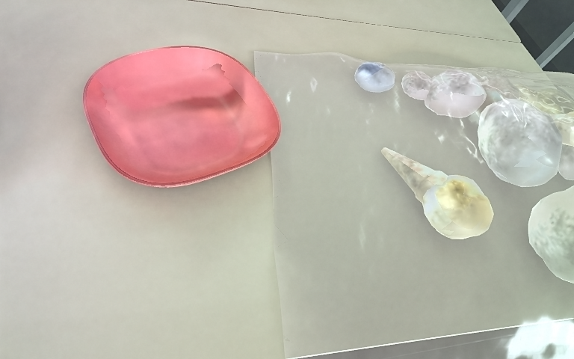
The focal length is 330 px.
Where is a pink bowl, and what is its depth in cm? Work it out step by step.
Position in the image: (179, 117)
Edges: (95, 141), (261, 85)
Apparent size = √((261 − 95)² + (141 − 85)²) = 175 px
True size ≈ 14.4 cm
Distance from the camera = focal length × true size ÷ apparent size = 330 × 14.4 ÷ 175 = 27.2 cm
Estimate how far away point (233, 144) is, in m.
0.293
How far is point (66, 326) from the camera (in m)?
0.199
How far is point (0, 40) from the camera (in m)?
0.305
